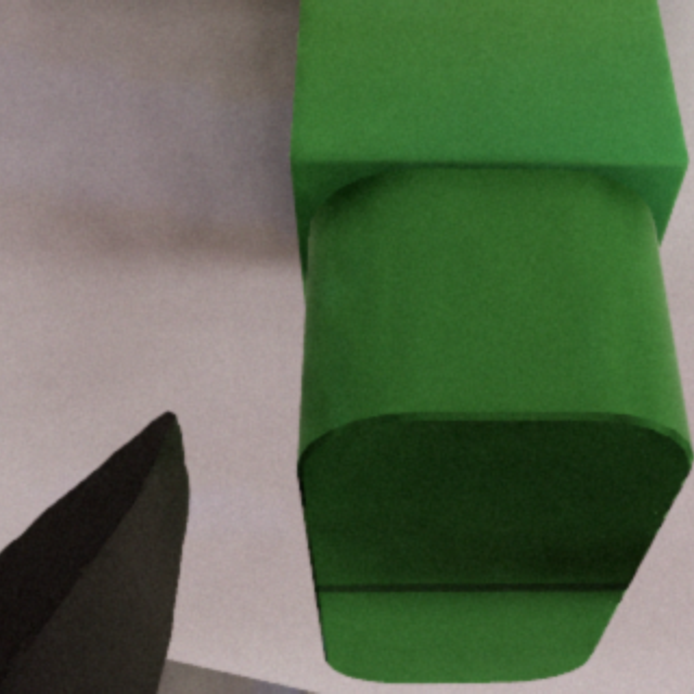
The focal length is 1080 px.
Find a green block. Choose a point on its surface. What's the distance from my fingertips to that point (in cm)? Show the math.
Where the fingertips would meet: at (503, 458), depth: about 10.2 cm
Green block: at (447, 302), depth: about 7.2 cm
Forward = object depth - fingertip depth = 7.2 - 10.2 = -3.0 cm
Right of the fingertips: about -0.6 cm
Down from the fingertips: about -1.3 cm
Distance = sqrt(forward^2 + right^2 + down^2) = sqrt((-3.0)^2 + (-0.6)^2 + (-1.3)^2) = 3.3 cm
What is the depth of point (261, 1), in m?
0.112
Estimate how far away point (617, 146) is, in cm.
7.9
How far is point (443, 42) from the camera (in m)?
0.085
